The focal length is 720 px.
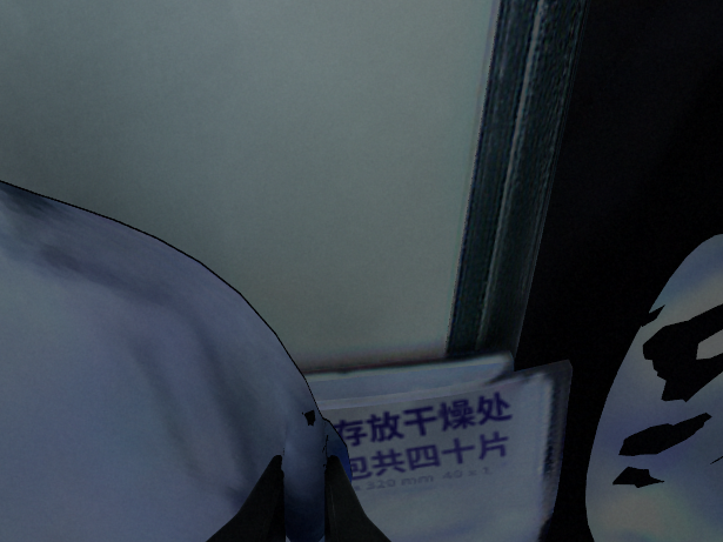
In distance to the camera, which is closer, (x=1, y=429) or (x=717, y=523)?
(x=1, y=429)

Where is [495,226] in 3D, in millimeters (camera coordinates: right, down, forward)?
(52, -17, 280)

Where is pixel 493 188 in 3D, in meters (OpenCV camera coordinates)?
(0.049, -0.031, 0.270)

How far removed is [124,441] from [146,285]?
2.31 inches

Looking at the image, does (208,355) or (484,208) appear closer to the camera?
(208,355)

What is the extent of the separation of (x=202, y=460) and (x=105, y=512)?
0.165 ft

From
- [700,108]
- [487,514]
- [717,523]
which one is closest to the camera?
[487,514]

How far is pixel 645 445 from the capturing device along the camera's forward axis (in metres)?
0.485

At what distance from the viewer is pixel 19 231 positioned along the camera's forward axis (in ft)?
0.512

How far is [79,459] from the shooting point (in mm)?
202

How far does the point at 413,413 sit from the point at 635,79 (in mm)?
248

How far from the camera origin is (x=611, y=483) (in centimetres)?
50.8

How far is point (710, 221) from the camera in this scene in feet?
1.366

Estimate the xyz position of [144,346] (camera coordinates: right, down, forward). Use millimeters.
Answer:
(-51, 18, 168)

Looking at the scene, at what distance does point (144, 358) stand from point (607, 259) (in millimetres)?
327

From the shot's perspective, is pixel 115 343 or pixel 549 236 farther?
pixel 549 236

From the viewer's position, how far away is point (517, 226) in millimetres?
284

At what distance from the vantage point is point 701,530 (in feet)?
1.768

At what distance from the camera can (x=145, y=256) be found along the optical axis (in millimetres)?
153

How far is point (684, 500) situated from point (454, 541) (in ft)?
0.834

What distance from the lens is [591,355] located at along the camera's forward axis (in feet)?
1.523

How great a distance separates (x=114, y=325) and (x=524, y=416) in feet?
0.647

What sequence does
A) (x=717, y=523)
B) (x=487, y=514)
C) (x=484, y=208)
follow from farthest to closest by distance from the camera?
(x=717, y=523), (x=487, y=514), (x=484, y=208)
